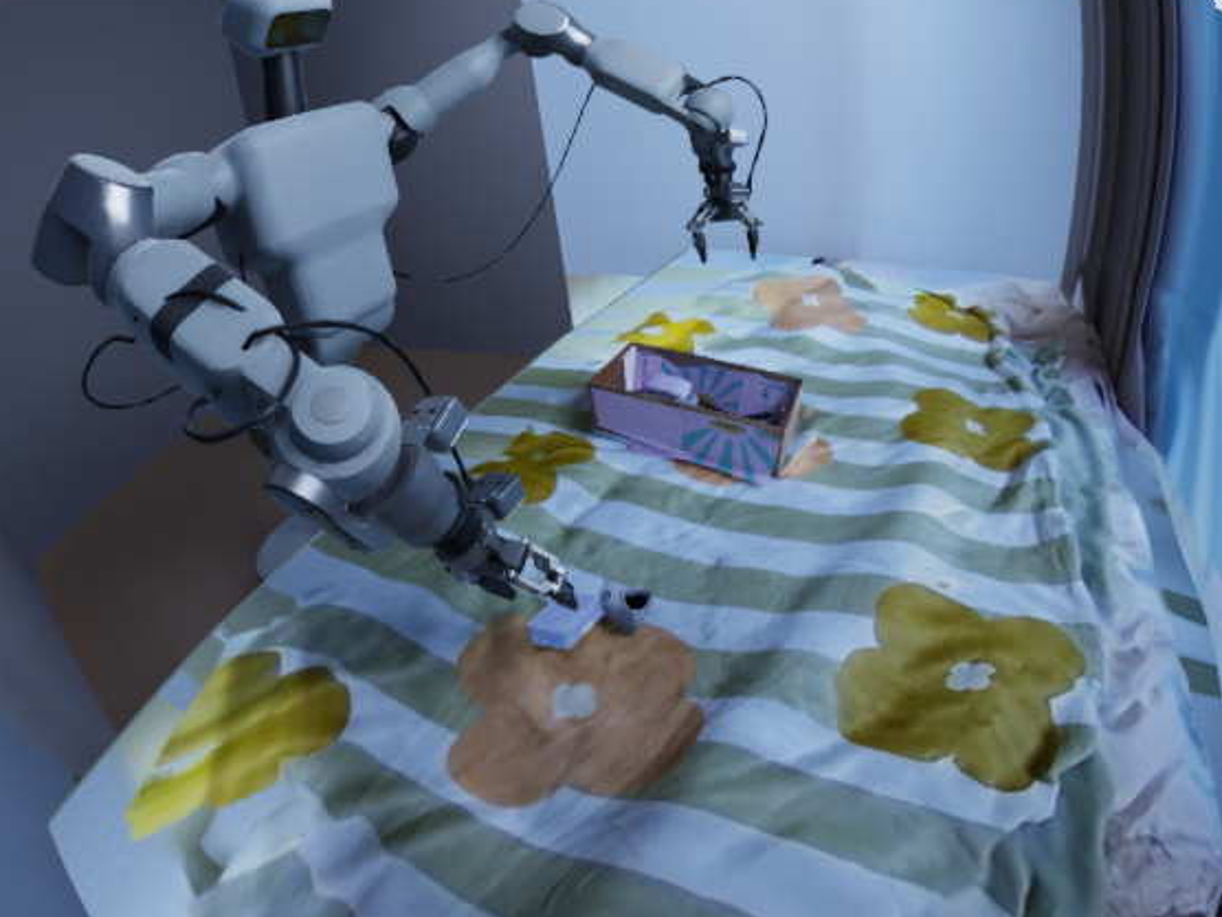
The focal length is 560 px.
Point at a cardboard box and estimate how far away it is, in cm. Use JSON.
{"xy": [774, 394], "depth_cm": 90.6}
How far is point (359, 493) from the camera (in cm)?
35.6
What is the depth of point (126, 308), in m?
0.290
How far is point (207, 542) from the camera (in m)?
1.807
